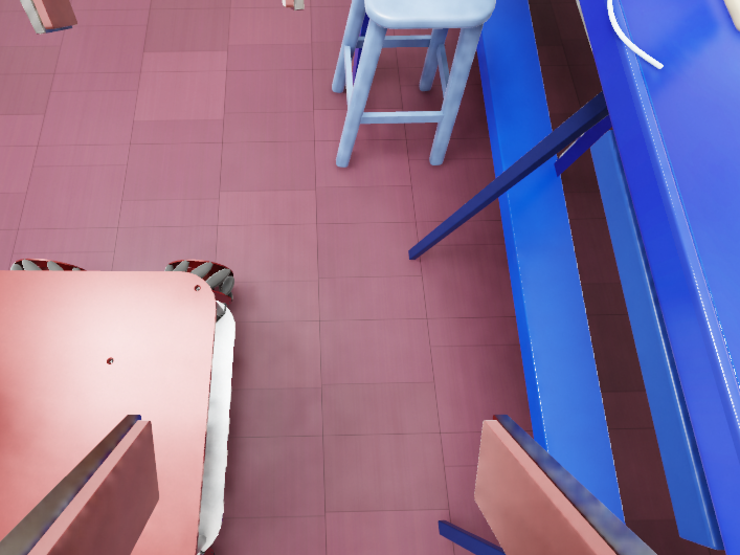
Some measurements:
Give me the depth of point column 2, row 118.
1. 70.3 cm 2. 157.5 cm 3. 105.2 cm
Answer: 3.
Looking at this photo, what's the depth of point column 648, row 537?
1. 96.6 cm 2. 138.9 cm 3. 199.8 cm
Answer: 1.
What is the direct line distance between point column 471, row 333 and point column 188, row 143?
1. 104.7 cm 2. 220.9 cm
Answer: 1.
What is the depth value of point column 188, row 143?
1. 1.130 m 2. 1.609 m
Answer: 1.
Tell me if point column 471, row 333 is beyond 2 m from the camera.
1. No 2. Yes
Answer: 1.
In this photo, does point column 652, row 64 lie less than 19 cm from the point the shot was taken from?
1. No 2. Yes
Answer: 1.
